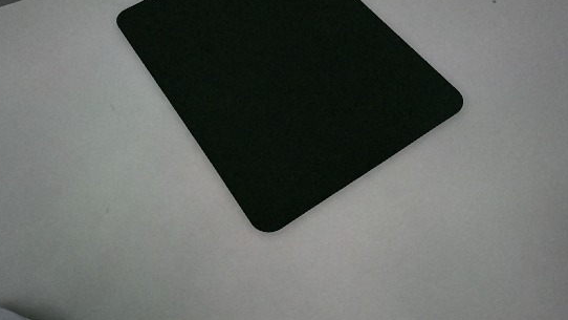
What's the range from the camera to the surface at (148, 254) (millimeters)?

The surface at (148, 254) sits about 372 mm away.

How far back from the lens is the surface at (222, 135) (millimeters)?

About 420 mm.

distance camera the surface at (448, 134)
Give it in millimeters.

417 mm.

Calculate the distance from the surface at (263, 177) to the surface at (135, 252). Give it in millimeters.

The distance is about 126 mm.

At what distance from the camera does the surface at (5, 174) appear (millimeters)?

I'd estimate 412 mm.

If I'm looking through this camera, how far away is the surface at (263, 177) (millimeters)?

About 398 mm from the camera.

